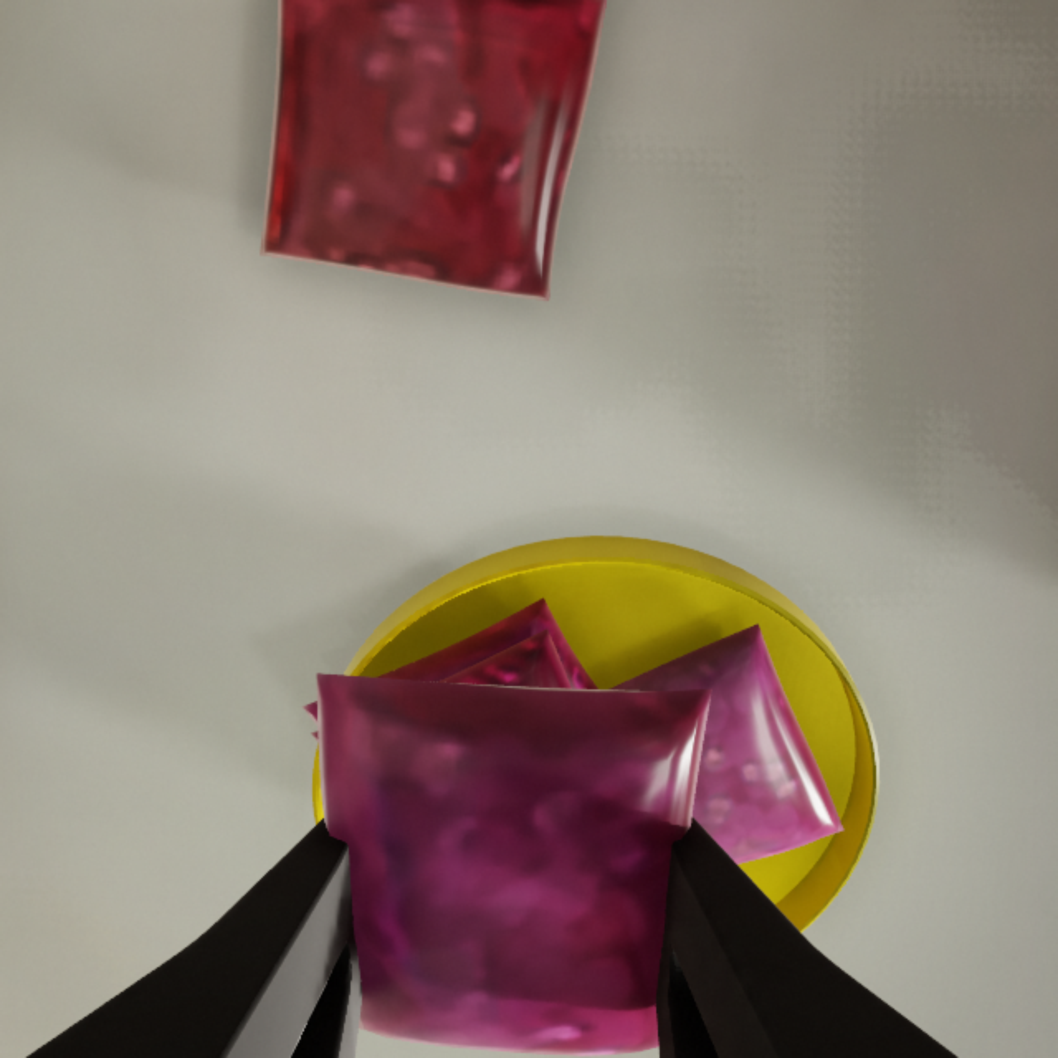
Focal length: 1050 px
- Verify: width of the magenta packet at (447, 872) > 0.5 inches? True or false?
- True
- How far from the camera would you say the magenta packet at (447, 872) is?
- 3.9 inches
